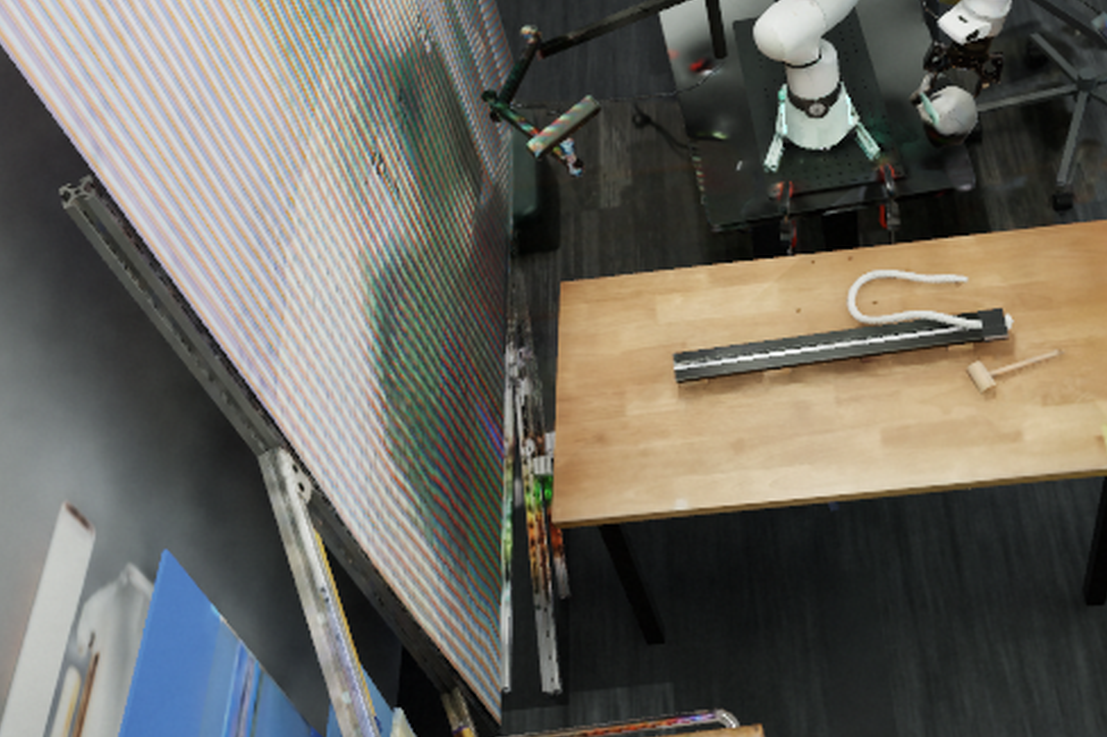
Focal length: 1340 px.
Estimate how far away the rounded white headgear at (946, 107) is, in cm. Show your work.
Actual size ≈ 11.9 cm
Opposite edges: (921, 120), (971, 95)
Apparent size = √((971 − 921)² + (120 − 95)²) = 56 px
Distance from the camera = focal length × actual size / apparent size = 1340 × 11.9 / 56 = 284.8 cm
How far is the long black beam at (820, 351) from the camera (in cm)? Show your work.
Actual size ≈ 68.0 cm
Opposite edges: (674, 371), (1011, 325)
Apparent size = √((1011 − 674)² + (371 − 325)²) = 340 px
Distance from the camera = focal length × actual size / apparent size = 1340 × 68.0 / 340 = 268.0 cm
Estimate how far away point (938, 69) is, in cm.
261.9
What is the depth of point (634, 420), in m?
2.727
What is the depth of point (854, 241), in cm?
312.4
